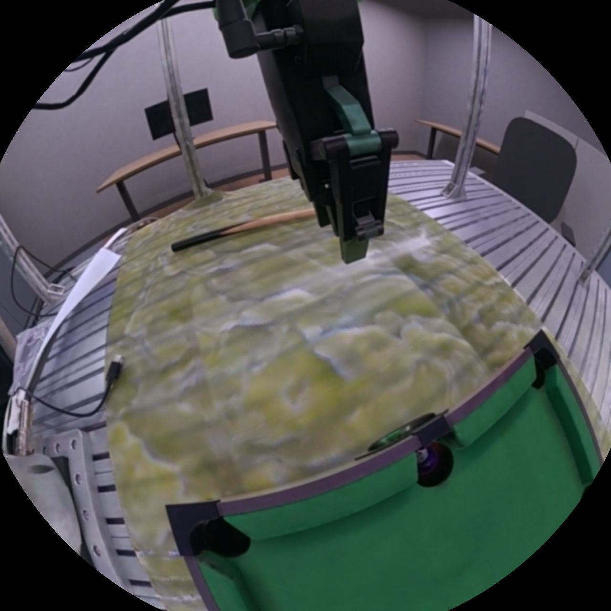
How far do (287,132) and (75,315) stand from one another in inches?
19.78

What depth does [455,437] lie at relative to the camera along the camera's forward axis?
0.112 metres

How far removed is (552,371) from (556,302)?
10.41 inches

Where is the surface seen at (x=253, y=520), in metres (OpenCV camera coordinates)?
(-0.030, 0.123, 0.090)

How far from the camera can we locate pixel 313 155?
0.354ft

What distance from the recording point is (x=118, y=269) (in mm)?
358

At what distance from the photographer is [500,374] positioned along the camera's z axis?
13.1 centimetres

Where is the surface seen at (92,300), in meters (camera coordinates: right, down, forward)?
(-0.406, -0.010, 0.312)

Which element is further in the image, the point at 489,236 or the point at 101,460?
the point at 489,236

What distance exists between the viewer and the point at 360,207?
0.126 meters

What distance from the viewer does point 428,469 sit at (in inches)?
4.94

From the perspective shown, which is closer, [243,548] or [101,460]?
[243,548]

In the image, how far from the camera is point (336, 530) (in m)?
0.095

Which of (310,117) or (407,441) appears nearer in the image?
(310,117)

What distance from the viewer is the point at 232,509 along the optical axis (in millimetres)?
94

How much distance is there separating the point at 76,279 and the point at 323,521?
628 mm

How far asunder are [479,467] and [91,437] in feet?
1.301
